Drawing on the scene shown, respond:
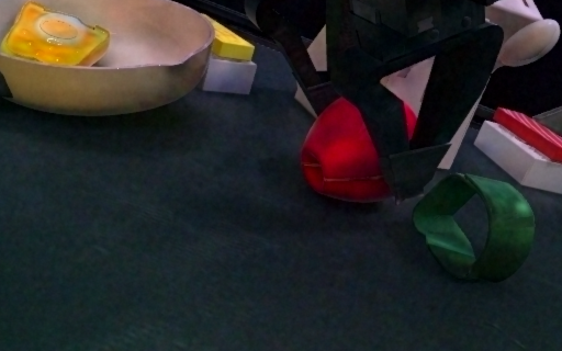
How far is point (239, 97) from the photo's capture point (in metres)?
0.359

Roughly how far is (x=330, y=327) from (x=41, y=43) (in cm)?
19.6

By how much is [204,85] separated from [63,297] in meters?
0.214

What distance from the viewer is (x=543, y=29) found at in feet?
0.905

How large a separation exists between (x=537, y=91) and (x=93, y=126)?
1.271 feet

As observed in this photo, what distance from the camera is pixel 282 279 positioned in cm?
18.7

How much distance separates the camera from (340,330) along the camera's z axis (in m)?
0.171

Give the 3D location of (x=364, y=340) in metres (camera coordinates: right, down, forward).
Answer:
(0.026, 0.051, 0.170)

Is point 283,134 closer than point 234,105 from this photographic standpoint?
Yes

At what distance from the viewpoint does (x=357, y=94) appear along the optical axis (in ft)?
0.553

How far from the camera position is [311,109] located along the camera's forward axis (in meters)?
0.360

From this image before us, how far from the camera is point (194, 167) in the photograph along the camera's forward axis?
0.802ft

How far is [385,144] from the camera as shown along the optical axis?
19.3 centimetres

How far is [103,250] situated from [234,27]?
0.408 metres

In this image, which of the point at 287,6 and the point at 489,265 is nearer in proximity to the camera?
the point at 489,265

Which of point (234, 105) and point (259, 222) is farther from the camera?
point (234, 105)

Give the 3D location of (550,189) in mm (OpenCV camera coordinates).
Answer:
(185, 9, 370)
